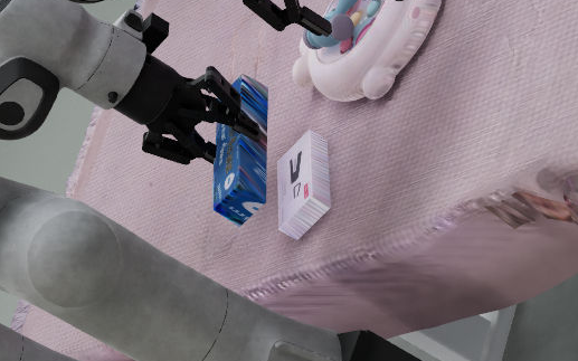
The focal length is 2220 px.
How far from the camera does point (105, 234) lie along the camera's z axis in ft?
6.95

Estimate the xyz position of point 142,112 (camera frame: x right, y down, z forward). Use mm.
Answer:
(-166, -77, 2514)

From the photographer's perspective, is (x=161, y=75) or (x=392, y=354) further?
(x=161, y=75)

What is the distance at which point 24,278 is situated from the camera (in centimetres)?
211.1

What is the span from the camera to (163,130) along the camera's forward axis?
2.56 m

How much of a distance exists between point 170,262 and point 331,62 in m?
0.45

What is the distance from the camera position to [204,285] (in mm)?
2253

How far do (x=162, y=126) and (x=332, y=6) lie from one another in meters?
0.28

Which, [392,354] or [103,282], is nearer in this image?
[103,282]

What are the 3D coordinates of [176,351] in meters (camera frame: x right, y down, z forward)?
(-0.113, 0.172, 2.233)

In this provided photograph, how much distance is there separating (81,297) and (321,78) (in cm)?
60.1

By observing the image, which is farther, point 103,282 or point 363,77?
point 363,77

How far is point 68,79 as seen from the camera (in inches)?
97.71

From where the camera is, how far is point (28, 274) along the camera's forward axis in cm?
210.0

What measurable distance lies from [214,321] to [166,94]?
1.201ft

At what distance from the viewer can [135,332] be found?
7.253 feet

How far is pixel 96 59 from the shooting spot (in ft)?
8.10
